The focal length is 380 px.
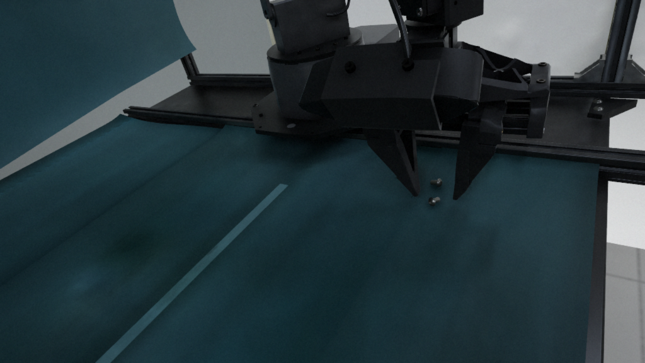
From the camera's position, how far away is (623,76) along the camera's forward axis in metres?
0.44

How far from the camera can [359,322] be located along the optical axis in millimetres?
266

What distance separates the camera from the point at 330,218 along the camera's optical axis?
36.5 centimetres

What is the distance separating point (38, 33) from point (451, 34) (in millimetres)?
617

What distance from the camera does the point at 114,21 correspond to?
667mm

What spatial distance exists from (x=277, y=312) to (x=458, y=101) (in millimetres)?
200

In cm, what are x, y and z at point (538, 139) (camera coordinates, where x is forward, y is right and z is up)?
(41.7, 23.4, 4.5)

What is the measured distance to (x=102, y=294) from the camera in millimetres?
340

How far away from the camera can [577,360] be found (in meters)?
0.22

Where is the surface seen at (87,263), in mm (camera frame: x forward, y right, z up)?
(382, -234, -81)

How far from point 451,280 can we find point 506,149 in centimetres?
16.9

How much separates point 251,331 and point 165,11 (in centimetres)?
69.1

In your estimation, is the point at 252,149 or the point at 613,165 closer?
the point at 613,165

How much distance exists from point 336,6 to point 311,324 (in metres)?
0.36

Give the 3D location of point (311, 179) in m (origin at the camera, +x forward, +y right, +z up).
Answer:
(0.428, -0.012, 0.002)

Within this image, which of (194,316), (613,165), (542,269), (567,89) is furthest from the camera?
(567,89)

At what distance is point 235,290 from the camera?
0.31 m

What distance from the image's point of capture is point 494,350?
232 mm

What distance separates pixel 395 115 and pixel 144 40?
2.242ft

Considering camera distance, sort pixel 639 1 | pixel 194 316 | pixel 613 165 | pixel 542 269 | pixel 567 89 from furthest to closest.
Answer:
pixel 567 89 → pixel 639 1 → pixel 613 165 → pixel 194 316 → pixel 542 269

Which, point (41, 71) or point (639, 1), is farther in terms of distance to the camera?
point (41, 71)

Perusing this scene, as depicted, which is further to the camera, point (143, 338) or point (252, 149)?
point (252, 149)

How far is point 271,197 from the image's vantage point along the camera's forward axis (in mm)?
414
